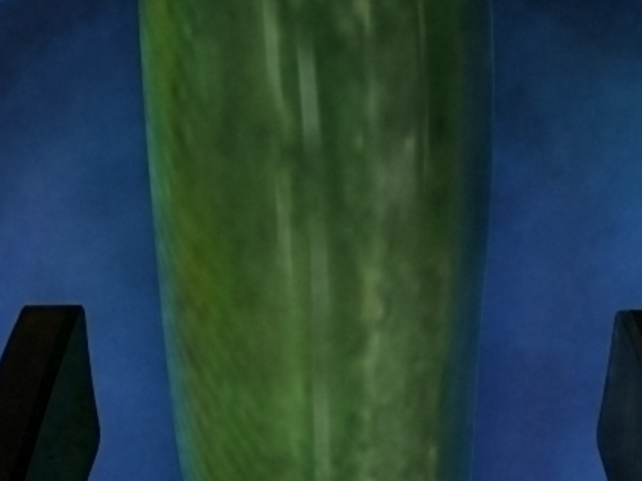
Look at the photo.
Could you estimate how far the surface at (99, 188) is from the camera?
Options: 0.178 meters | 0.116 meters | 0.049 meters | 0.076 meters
0.178 meters

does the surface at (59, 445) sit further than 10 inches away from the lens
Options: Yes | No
No

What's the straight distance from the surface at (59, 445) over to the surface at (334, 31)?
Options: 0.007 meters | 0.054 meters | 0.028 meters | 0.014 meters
0.054 meters

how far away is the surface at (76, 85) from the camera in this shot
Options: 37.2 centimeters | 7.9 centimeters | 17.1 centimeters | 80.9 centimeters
17.1 centimeters

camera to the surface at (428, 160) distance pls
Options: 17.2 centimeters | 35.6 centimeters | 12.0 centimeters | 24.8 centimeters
12.0 centimeters

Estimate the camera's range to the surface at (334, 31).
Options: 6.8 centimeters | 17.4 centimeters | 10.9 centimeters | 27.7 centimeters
10.9 centimeters

